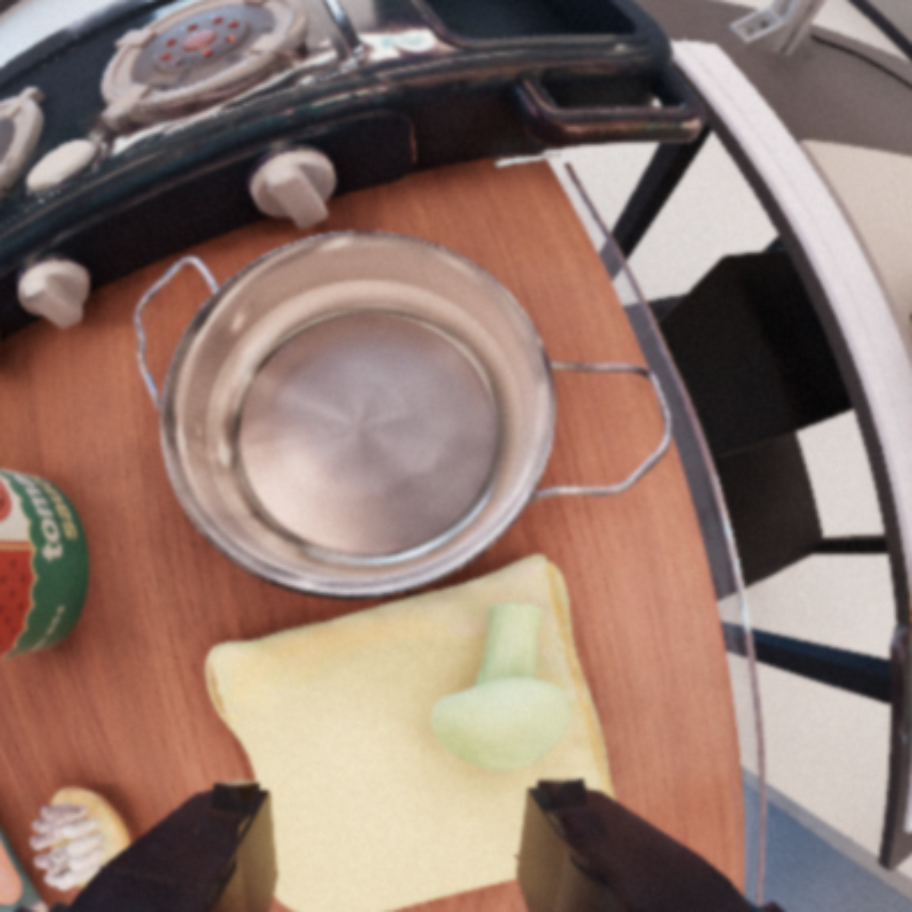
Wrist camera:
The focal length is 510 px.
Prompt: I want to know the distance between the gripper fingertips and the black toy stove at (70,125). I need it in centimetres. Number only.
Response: 24.1

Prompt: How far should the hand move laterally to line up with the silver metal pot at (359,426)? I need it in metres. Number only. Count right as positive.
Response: -0.011

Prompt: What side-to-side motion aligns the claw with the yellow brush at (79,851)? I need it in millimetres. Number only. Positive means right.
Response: -97

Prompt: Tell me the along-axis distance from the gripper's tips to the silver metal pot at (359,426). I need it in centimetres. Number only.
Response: 6.5

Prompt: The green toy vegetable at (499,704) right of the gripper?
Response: yes

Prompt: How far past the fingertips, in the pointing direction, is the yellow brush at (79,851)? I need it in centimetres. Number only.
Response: 3.7

